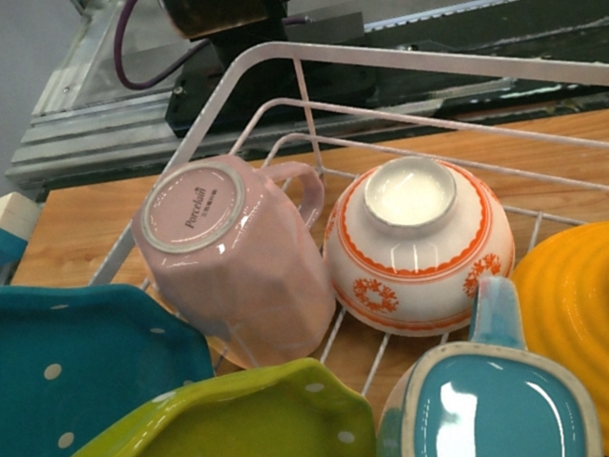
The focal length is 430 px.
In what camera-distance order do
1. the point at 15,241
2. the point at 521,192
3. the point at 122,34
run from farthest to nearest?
the point at 15,241 > the point at 122,34 > the point at 521,192

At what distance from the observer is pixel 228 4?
295 mm

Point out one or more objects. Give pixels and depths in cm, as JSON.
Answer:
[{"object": "white bowl", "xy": [430, 260], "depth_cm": 22.0}, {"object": "pink mug", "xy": [204, 222], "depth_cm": 17.9}]

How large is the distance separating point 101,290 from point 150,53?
0.44m

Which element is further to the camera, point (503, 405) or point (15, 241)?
point (15, 241)

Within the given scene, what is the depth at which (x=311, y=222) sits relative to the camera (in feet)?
0.92

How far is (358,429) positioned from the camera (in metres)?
0.18

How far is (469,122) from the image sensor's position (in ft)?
1.21

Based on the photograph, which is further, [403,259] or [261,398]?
[403,259]

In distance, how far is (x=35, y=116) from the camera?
527 millimetres

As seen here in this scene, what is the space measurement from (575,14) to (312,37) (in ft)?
0.74

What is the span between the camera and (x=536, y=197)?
302mm

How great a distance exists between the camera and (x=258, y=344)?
21.7cm

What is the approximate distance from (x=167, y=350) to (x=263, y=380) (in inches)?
4.39

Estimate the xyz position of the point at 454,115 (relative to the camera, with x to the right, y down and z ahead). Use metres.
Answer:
(0.127, -0.095, 0.373)

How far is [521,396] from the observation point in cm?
12.4

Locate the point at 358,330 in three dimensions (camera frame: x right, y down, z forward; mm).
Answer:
(35, 67, 283)

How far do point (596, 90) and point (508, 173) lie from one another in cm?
15.8
